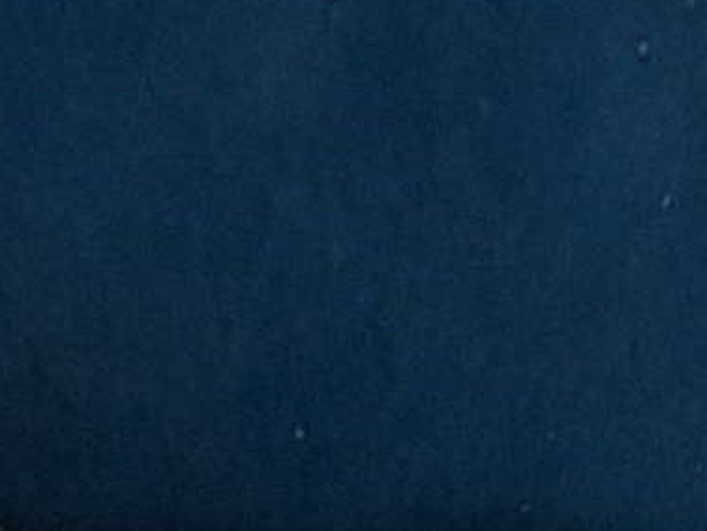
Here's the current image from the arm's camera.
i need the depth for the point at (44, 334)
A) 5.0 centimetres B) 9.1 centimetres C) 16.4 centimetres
C)
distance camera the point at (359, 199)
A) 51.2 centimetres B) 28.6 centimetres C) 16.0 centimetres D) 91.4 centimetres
C)
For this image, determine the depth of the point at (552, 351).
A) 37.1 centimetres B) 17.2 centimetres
B)
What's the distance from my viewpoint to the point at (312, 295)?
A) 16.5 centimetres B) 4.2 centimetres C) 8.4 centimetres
A)
